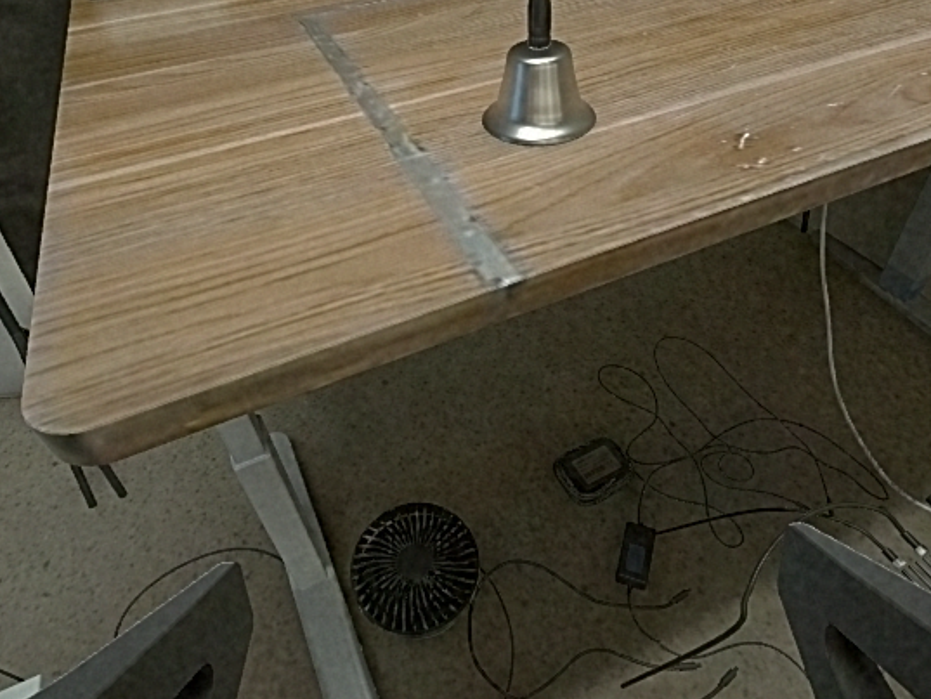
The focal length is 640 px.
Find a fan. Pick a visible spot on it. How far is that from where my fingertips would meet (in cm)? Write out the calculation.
Where the fingertips would meet: pixel (509, 574), depth ≈ 10.6 cm
Fan: pixel (392, 569), depth ≈ 100.7 cm
Ahead = object depth − fingertip depth = 100.7 − 10.6 = 90.1 cm
Right of the fingertips ≈ -14.1 cm
Down from the fingertips ≈ 38.2 cm
Distance = √(ahead² + right² + down²) = √(90.1² + (-14.1)² + 38.2²) = 98.9 cm
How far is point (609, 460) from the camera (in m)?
1.21
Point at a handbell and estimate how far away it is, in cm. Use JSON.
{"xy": [546, 99], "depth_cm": 40.1}
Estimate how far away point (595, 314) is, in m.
1.55
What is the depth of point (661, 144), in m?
0.40
